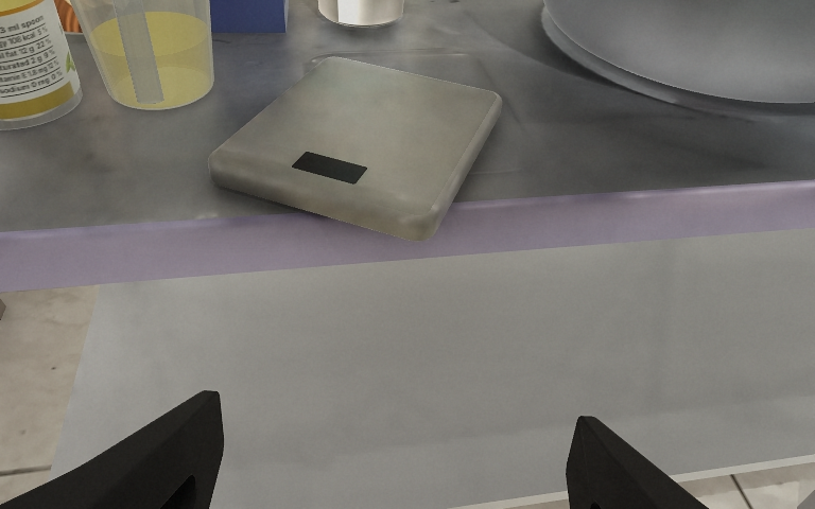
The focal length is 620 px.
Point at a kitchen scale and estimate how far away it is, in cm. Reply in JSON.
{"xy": [323, 161], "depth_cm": 35.6}
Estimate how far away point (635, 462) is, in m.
0.090
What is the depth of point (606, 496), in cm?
9.3
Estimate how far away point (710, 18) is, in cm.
41.4
